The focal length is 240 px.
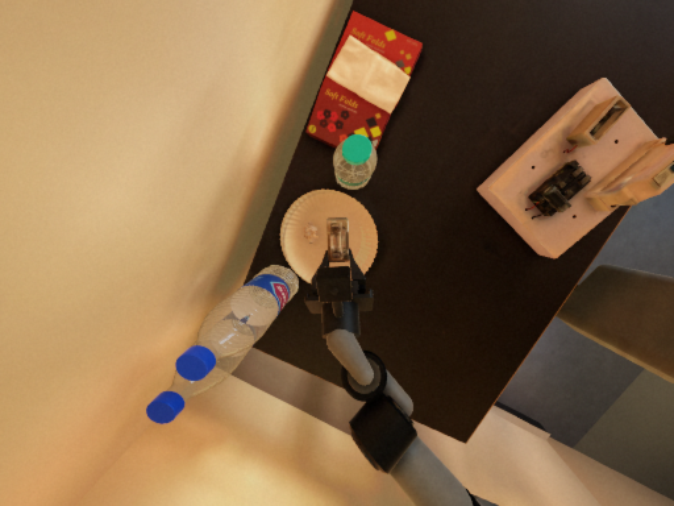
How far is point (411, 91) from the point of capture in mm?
443

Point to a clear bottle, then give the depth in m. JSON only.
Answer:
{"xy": [223, 334], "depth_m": 0.271}

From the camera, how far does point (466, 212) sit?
0.475m

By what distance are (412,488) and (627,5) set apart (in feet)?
2.636

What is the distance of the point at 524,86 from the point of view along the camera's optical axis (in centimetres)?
43.0

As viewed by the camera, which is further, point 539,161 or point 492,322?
point 492,322

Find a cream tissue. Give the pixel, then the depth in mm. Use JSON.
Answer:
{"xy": [367, 70], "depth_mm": 418}

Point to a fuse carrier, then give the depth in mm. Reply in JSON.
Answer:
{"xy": [341, 245], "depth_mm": 407}

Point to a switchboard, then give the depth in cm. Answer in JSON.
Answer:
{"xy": [556, 196], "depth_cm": 39.4}

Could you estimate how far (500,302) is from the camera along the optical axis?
50.3 centimetres

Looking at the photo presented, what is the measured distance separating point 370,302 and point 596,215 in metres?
0.443

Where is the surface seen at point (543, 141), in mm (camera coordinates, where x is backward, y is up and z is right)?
(-408, 192, 355)

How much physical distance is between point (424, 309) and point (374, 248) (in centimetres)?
18.3

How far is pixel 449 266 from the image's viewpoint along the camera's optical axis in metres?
0.496

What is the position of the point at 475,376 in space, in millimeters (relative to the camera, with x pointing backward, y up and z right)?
(-536, -279, 315)

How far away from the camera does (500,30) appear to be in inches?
16.41

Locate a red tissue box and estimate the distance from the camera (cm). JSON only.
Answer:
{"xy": [345, 119], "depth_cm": 43.9}

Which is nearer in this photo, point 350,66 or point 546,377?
point 350,66

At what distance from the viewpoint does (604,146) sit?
0.404m

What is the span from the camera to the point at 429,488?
0.267 m

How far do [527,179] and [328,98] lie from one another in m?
0.385

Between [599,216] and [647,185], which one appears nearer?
[647,185]
